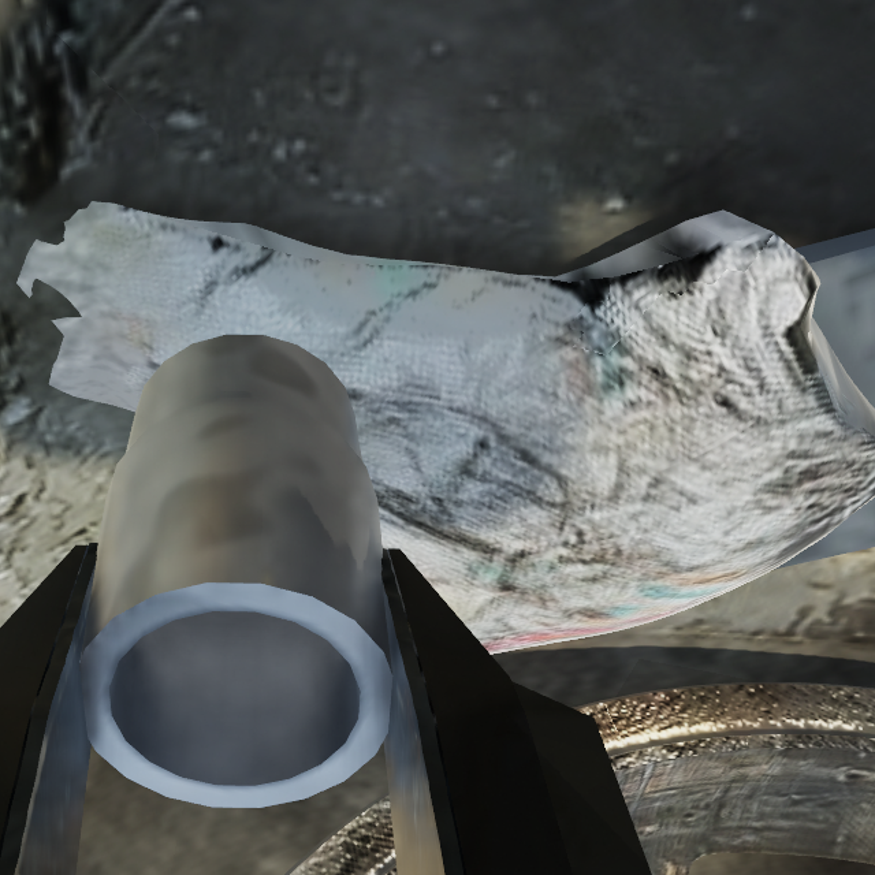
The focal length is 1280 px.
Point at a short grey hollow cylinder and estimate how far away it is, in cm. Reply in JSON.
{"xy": [201, 591], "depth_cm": 10.0}
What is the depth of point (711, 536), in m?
0.347
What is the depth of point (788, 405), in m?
0.332
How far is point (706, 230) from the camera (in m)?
0.333
